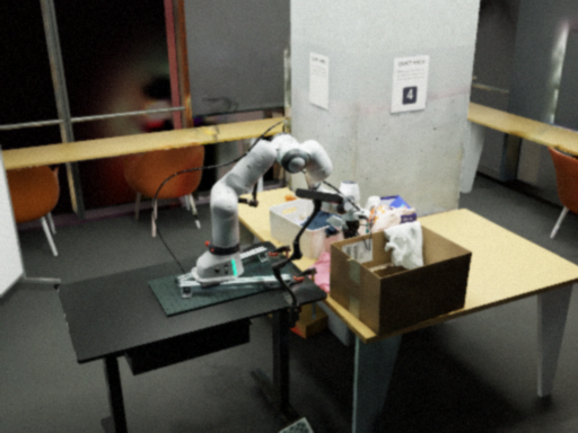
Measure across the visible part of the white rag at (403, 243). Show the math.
True size ≈ 20.2 cm
Endpoints: (402, 224), (405, 268)
Size in pixels = √((405 − 402)² + (268 − 224)²) = 44 px
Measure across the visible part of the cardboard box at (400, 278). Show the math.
True size ≈ 60.8 cm
Endpoints: (329, 295), (470, 262)
Size in pixels = √((470 − 329)² + (295 − 262)²) = 145 px
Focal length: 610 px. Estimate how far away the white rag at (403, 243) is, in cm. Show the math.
Distance from the camera = focal length × true size / size in pixels = 610 × 20.2 / 44 = 280.0 cm
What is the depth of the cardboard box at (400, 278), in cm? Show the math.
Distance from the camera = focal length × true size / size in pixels = 610 × 60.8 / 145 = 255.8 cm
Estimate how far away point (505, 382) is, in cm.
332.1
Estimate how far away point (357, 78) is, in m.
3.034
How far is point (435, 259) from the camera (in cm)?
272.6
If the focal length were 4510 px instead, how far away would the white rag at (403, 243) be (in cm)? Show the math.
Distance from the camera = focal length × true size / size in pixels = 4510 × 20.2 / 44 = 2070.5 cm
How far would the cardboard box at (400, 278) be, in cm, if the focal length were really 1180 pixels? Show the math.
Distance from the camera = focal length × true size / size in pixels = 1180 × 60.8 / 145 = 494.8 cm
